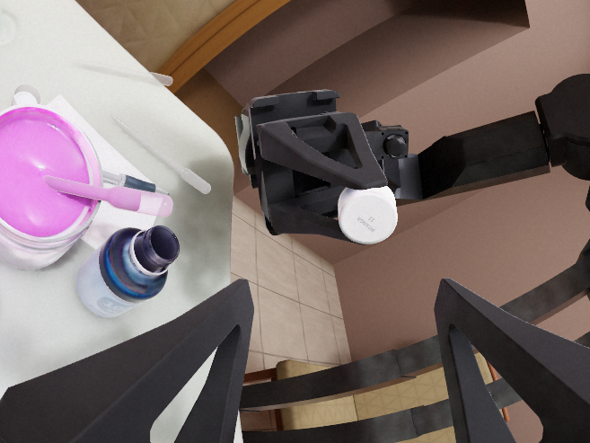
I need to move sideways to line up with the pink pipette @ (116,198), and the move is 13.4 cm left.
Checking the dark blue container against the clear pipette @ (158,77), the one nearer my gripper is the dark blue container.
Counting only the direction the gripper points, the pink pipette @ (116,198) is ahead of the jaw tips by 6.2 cm.
The distance separating the spot at (12,115) from the fingertips is 21.5 cm.
